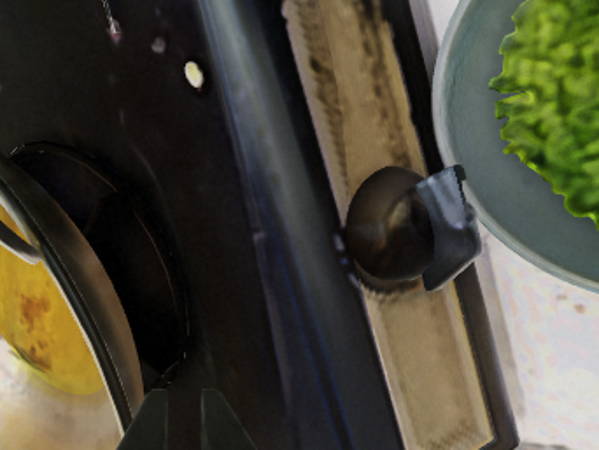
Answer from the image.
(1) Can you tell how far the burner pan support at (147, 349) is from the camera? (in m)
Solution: Estimated at 0.336 m.
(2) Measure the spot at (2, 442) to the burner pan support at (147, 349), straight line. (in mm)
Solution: Approximately 136 mm.
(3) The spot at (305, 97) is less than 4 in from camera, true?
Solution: No.
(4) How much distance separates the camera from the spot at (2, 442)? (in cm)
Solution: Looks like 37.3 cm.
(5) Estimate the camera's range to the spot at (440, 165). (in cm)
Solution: It's roughly 31.2 cm from the lens.
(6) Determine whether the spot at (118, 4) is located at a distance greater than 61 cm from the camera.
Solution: No.
